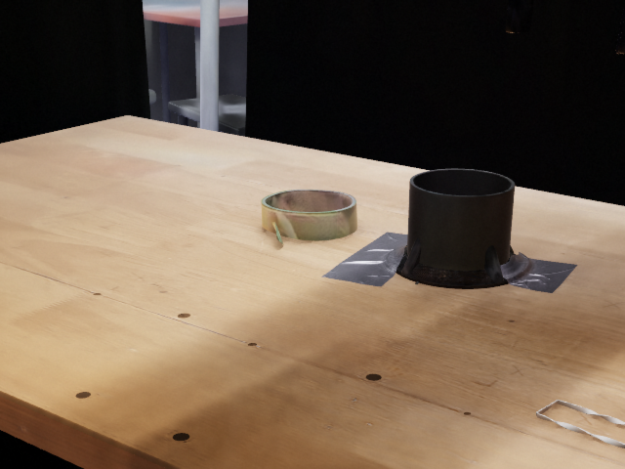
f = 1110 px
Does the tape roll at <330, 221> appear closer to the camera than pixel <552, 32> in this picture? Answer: yes
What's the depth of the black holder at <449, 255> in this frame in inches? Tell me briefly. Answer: Approximately 32.6 in.
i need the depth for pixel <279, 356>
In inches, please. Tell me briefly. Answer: Somewhere near 27.8 in.
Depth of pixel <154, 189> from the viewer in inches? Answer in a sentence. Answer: I'd estimate 42.3 in.
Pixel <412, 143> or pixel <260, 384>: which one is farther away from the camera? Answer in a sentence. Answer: That would be pixel <412, 143>.
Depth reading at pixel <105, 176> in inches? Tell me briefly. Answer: Depth: 44.1 in.
